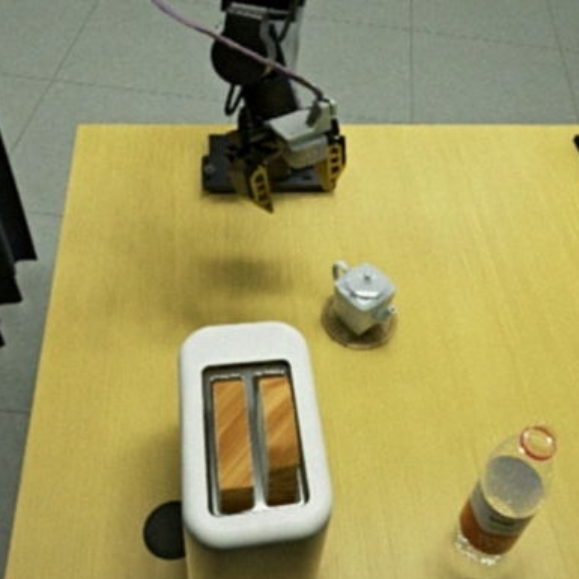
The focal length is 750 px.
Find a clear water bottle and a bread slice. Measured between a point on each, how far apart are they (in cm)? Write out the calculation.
Clear water bottle: at (513, 463), depth: about 65.4 cm
Bread slice: at (230, 435), depth: about 63.7 cm
Gap across the image: about 24.5 cm
Depth gap = 65.4 - 63.7 = 1.7 cm
Total distance = sqrt(gap across the image^2 + depth gap^2) = sqrt(24.5^2 + 1.7^2) = 24.6 cm
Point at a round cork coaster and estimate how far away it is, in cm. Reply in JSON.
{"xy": [351, 339], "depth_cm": 95.3}
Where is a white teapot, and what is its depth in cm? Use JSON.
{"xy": [370, 307], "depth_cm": 91.1}
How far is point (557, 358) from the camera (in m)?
0.974
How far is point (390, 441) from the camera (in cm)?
86.5
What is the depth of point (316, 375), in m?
0.915
